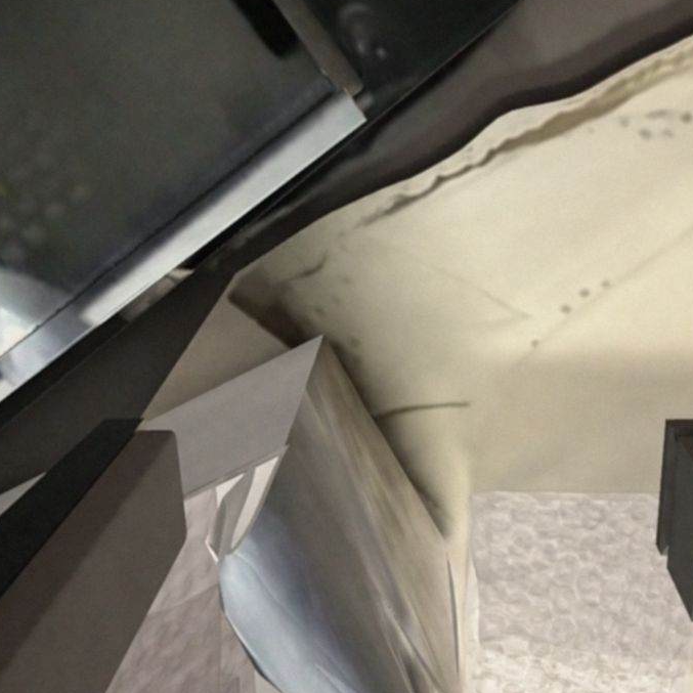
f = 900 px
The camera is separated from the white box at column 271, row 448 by 0.235 m.
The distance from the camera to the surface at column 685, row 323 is 0.308 m.
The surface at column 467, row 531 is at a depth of 0.339 m.
